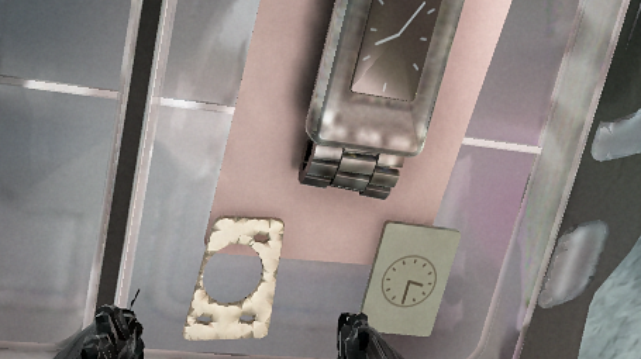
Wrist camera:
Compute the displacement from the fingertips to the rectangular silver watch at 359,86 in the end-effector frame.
Right: 0.022 m, up: 0.010 m, forward: 0.060 m
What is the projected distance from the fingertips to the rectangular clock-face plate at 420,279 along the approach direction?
0.067 m
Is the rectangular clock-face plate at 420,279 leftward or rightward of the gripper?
Right
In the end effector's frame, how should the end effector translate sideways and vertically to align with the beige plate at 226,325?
Left: 0.006 m, down: 0.048 m
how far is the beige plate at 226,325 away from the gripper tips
0.075 m
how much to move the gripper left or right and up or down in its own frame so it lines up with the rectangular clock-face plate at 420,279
Right: 0.039 m, down: 0.042 m
